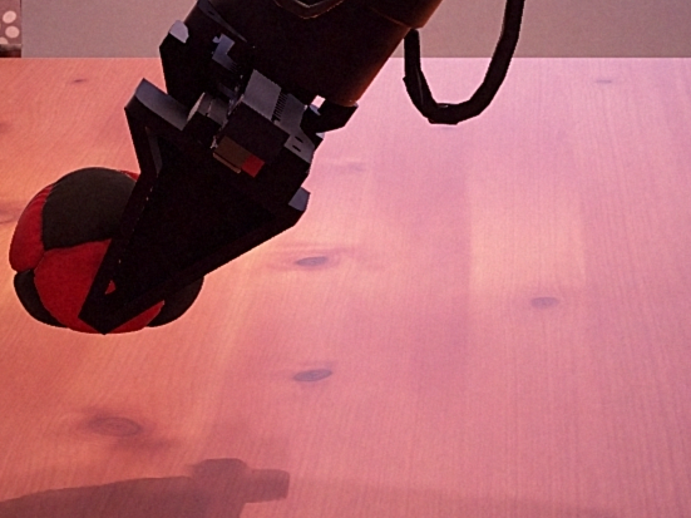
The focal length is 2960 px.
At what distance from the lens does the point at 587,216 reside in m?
1.310

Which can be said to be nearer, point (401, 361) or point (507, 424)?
point (507, 424)

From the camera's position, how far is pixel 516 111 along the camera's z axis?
1540mm

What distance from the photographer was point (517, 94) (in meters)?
1.582

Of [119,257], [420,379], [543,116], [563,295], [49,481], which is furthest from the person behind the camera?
[543,116]

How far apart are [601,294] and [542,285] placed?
27 mm

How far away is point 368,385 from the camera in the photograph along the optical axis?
1064mm

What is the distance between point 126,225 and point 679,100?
71.5cm

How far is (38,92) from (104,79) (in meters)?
0.047

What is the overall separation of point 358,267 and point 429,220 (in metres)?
0.088

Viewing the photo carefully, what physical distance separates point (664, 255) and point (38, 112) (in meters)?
0.440

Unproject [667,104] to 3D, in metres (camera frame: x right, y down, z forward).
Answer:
(0.169, -0.081, 1.549)

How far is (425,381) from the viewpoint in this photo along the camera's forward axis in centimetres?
106.7

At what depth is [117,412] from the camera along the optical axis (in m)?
1.038

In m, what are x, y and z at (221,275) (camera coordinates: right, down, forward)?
(-0.051, 0.007, 1.220)

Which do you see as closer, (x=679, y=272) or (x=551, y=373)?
(x=551, y=373)

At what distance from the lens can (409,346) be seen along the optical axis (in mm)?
1112

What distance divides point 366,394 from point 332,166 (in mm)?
377

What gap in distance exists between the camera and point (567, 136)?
4.845 ft

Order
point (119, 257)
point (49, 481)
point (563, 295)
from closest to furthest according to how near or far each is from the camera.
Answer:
point (119, 257), point (49, 481), point (563, 295)

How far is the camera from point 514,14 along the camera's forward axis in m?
0.894

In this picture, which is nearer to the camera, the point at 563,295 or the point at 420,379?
the point at 420,379

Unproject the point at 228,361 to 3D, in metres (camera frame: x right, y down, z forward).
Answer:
(-0.043, 0.038, 1.096)
